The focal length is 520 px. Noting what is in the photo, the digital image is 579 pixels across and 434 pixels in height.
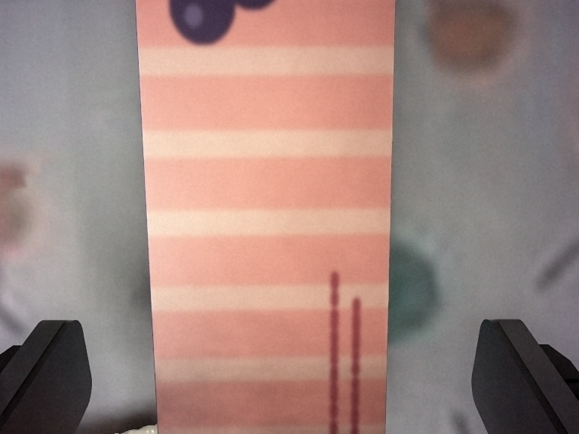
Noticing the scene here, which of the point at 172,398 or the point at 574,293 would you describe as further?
the point at 574,293

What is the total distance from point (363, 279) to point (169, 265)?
0.122ft

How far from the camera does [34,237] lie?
0.139 metres

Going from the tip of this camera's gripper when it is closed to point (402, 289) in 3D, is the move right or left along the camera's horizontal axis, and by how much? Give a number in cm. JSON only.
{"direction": "right", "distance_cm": 3.3}

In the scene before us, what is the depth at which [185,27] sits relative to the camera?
0.092 meters

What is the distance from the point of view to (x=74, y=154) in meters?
0.135

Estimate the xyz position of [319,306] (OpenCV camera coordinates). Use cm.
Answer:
(0.6, 1.7, 10.1)

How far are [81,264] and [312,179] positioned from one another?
0.076 m

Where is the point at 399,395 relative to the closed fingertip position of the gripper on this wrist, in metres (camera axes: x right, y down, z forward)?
(0.033, 0.023, 0.029)

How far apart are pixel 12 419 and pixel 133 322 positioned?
6.0cm

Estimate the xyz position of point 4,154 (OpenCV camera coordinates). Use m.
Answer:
(-0.073, -0.016, 0.135)

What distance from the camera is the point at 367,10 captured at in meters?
0.093

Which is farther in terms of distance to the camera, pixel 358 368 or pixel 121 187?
pixel 121 187

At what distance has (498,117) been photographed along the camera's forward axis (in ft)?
0.448

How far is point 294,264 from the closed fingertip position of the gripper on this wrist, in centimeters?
2.7

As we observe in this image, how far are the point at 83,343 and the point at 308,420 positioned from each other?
0.051 meters

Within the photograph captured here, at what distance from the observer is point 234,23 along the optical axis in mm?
93

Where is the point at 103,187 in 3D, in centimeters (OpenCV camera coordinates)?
(-4.9, -0.8, 13.7)

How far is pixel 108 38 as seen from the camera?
0.130 metres

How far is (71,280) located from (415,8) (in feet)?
0.376

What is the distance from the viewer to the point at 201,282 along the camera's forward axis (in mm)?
100

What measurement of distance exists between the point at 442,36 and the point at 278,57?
0.059 m

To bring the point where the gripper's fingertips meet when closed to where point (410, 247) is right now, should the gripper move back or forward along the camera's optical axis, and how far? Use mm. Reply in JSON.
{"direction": "forward", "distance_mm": 22}

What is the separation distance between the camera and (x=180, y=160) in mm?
96

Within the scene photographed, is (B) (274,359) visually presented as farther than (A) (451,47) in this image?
No
